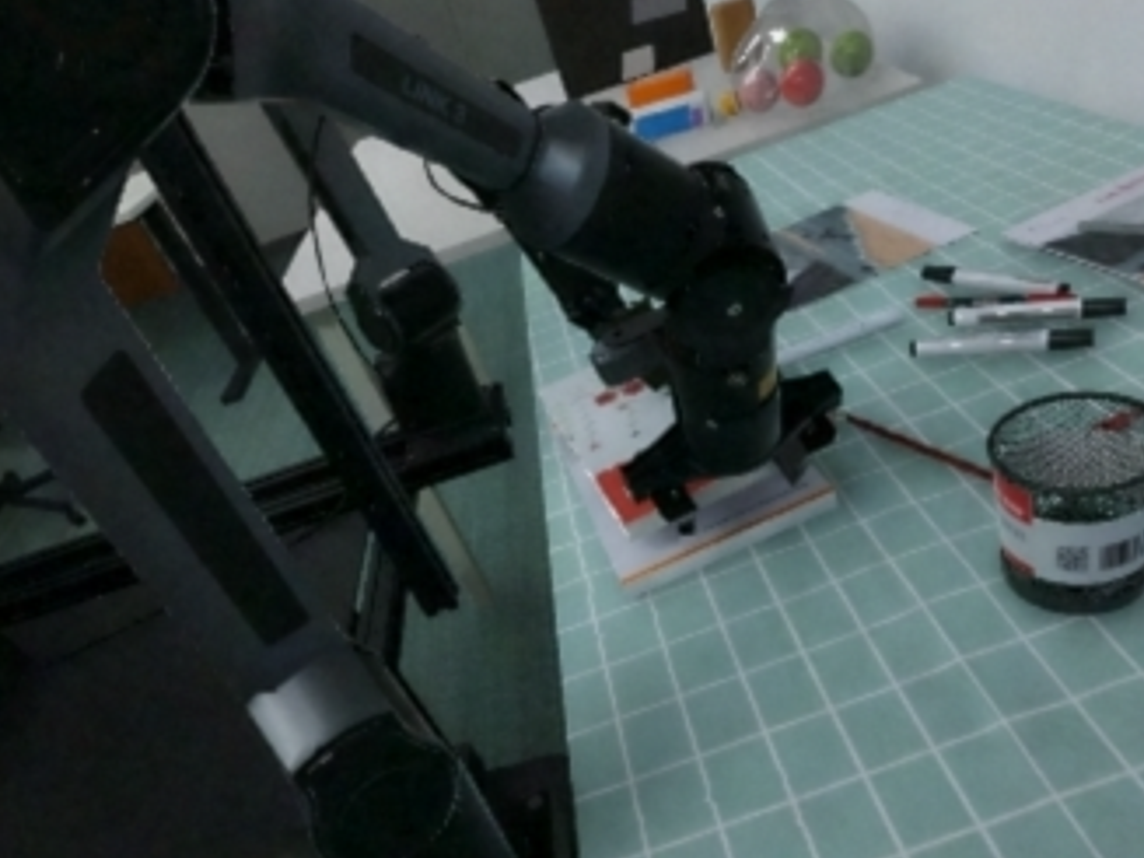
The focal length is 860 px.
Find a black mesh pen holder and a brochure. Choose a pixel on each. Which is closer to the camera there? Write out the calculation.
Black mesh pen holder: pixel (1075, 569), depth ~ 46.9 cm
Brochure: pixel (869, 218), depth ~ 99.6 cm
Comparison: 46.9 < 99.6
Closer to the camera: black mesh pen holder
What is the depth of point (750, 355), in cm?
42.0
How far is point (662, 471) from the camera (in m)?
0.518
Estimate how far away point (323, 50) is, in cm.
26.2
